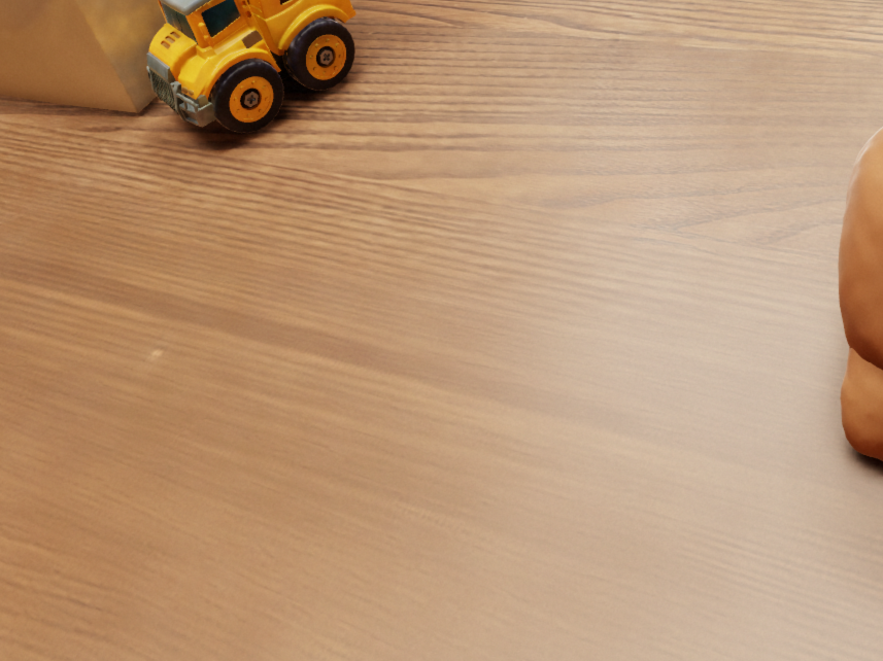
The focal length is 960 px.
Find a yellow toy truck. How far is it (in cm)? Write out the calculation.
Pixel: (278, 18)
Edge pixels: (159, 6), (352, 6)
Size in the image = 352 - 159 = 193 px
True size ≈ 8.8 cm
Distance from the camera = focal length · true size / size in the image = 960 · 8.8 / 193 = 43.8 cm
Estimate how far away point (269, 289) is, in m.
0.368
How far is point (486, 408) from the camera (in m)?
0.306
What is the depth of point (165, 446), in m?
0.320
